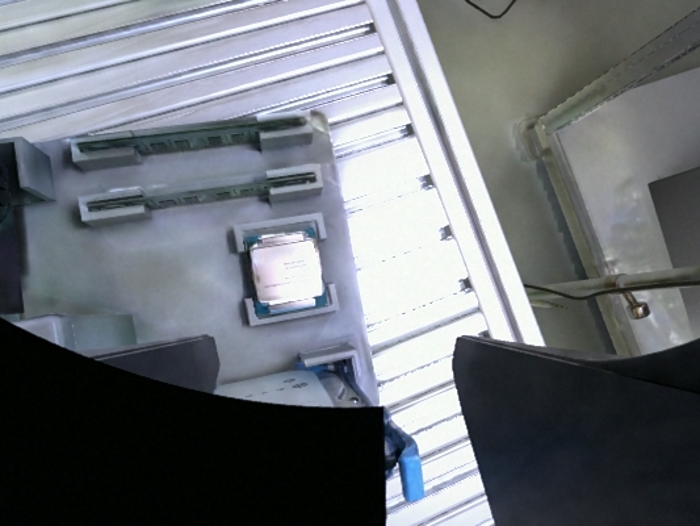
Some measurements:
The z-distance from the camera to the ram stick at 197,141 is 30.7cm.
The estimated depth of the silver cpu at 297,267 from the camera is 31.0cm.
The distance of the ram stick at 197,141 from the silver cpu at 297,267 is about 10.1cm.
